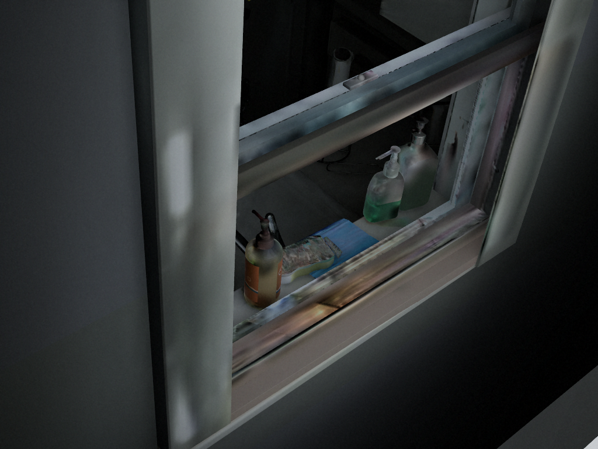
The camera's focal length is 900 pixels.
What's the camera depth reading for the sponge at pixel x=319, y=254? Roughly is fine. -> 1.6 meters
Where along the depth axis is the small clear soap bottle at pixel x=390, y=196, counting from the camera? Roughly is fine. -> 1.7 meters
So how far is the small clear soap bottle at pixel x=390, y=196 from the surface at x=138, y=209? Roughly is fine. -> 0.8 meters
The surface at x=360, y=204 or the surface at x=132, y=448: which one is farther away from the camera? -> The surface at x=360, y=204
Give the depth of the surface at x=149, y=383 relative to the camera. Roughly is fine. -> 1.2 meters
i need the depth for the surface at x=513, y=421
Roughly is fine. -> 2.7 meters
